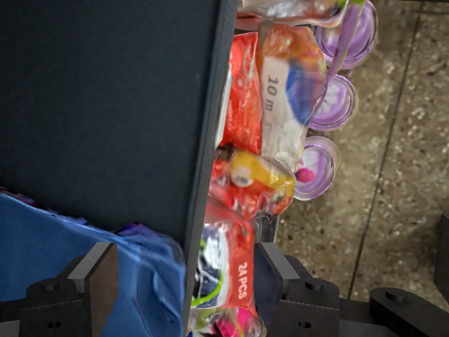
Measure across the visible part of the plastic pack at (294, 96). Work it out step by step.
Real size ≈ 9.8 cm
Endpoints: (260, 98), (326, 95)
Size in the image = √((326 − 260)² + (98 − 95)²) = 66 px
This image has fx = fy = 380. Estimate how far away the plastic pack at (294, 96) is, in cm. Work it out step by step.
Distance from the camera = focal length × real size ÷ size in the image = 380 × 9.8 ÷ 66 = 56.4 cm
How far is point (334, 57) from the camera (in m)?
0.504
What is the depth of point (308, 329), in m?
0.069
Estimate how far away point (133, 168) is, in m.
0.341
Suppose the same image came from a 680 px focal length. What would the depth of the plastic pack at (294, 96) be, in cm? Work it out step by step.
Distance from the camera = focal length × real size ÷ size in the image = 680 × 9.8 ÷ 66 = 101.0 cm
